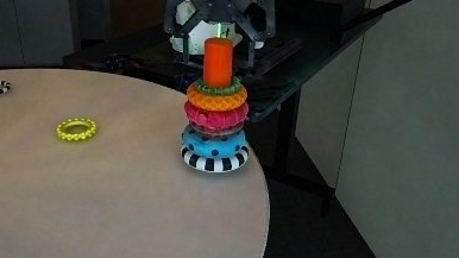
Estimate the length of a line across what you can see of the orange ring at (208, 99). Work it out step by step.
Physical size ≈ 8.5 cm
Edges: (186, 94), (246, 98)
Size in the image = sqrt((246 - 186)^2 + (98 - 94)^2) = 60 px
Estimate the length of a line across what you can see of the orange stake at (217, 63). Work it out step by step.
Physical size ≈ 7.2 cm
Edges: (216, 87), (219, 36)
Size in the image = sqrt((219 - 216)^2 + (87 - 36)^2) = 51 px
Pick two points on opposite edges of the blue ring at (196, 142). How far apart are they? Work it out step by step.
Physical size ≈ 8.9 cm
Edges: (183, 139), (242, 145)
Size in the image = sqrt((242 - 183)^2 + (145 - 139)^2) = 59 px
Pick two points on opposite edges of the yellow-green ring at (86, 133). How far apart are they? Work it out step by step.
Physical size ≈ 6.9 cm
Edges: (56, 129), (96, 129)
Size in the image = 96 - 56 = 40 px
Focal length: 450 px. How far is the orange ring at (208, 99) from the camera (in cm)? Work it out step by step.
Depth = focal length * physical size / size in the image = 450 * 8.5 / 60 = 63.8 cm
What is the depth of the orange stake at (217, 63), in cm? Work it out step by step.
Depth = focal length * physical size / size in the image = 450 * 7.2 / 51 = 63.5 cm
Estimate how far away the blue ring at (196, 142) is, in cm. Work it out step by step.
Depth = focal length * physical size / size in the image = 450 * 8.9 / 59 = 67.9 cm
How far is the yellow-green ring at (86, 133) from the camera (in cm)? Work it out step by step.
Depth = focal length * physical size / size in the image = 450 * 6.9 / 40 = 77.6 cm
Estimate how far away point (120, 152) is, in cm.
72.5
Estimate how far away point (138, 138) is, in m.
0.768
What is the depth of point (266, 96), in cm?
106.0
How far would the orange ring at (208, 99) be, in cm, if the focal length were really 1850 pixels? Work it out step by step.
Depth = focal length * physical size / size in the image = 1850 * 8.5 / 60 = 262.1 cm
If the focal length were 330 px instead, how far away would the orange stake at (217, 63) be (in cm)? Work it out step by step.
Depth = focal length * physical size / size in the image = 330 * 7.2 / 51 = 46.6 cm
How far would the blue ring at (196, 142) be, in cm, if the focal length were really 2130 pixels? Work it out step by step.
Depth = focal length * physical size / size in the image = 2130 * 8.9 / 59 = 321.3 cm
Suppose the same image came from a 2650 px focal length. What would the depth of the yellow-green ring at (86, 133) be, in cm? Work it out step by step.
Depth = focal length * physical size / size in the image = 2650 * 6.9 / 40 = 457.1 cm
